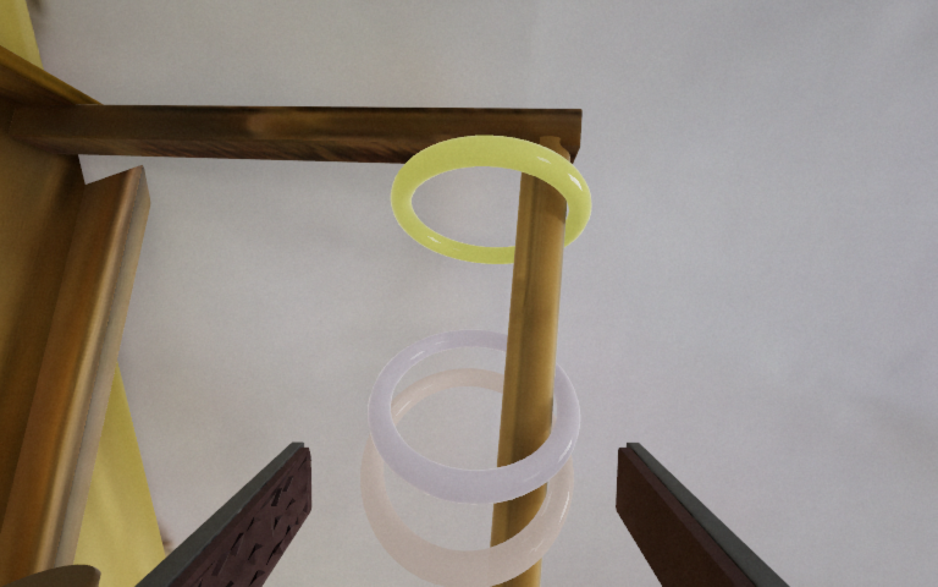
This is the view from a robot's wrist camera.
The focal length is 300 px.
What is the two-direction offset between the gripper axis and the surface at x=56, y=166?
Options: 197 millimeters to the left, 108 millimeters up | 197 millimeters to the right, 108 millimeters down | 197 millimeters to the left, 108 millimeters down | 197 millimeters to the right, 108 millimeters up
197 millimeters to the left, 108 millimeters up
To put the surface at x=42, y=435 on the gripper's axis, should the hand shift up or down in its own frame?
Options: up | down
down
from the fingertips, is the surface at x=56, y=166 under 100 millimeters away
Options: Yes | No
No
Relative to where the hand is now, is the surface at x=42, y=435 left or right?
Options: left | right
left
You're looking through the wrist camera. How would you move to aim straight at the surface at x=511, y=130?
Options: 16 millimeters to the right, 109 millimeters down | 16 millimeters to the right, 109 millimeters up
16 millimeters to the right, 109 millimeters up
